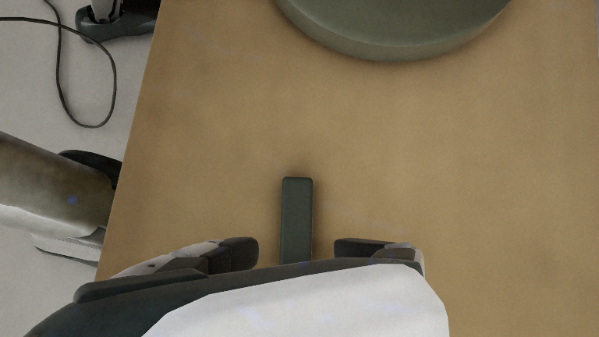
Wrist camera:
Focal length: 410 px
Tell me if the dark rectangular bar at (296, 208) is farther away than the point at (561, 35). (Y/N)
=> N
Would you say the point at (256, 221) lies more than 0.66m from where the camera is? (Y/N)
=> N
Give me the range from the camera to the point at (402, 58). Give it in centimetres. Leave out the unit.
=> 28.8
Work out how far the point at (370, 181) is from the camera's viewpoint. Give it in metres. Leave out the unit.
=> 0.273
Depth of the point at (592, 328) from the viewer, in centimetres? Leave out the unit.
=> 25.4
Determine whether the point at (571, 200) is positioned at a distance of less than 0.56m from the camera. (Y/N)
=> Y
